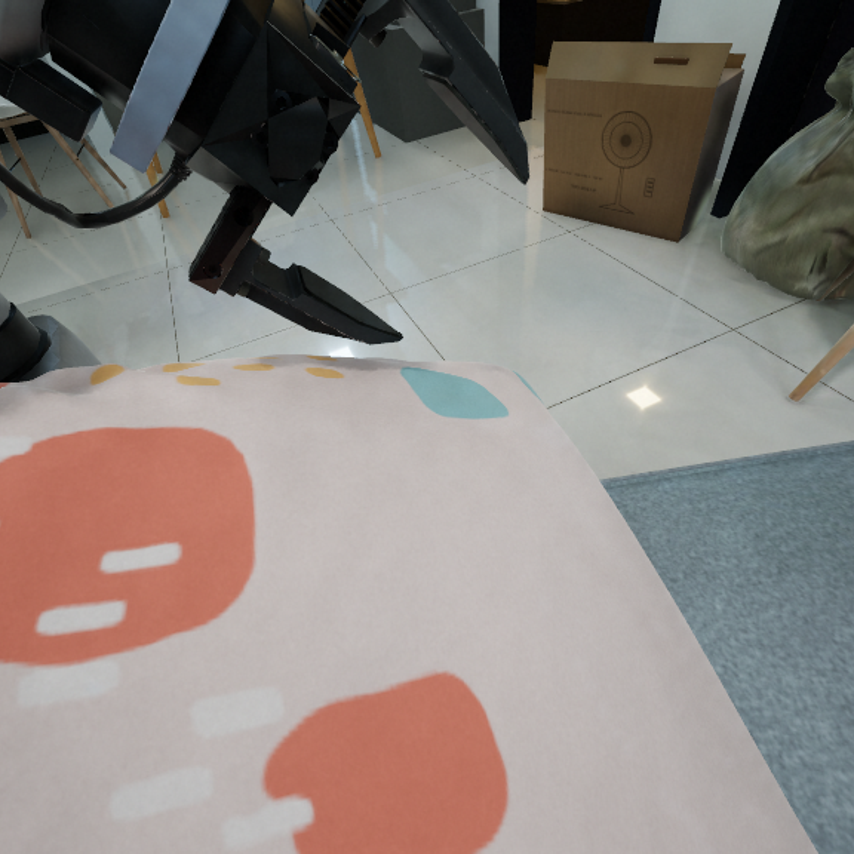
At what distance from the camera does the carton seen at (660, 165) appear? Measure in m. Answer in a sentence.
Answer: The distance between the camera and the carton seen at (660, 165) comes out to 1.26 m.
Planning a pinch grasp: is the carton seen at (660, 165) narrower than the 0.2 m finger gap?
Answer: no
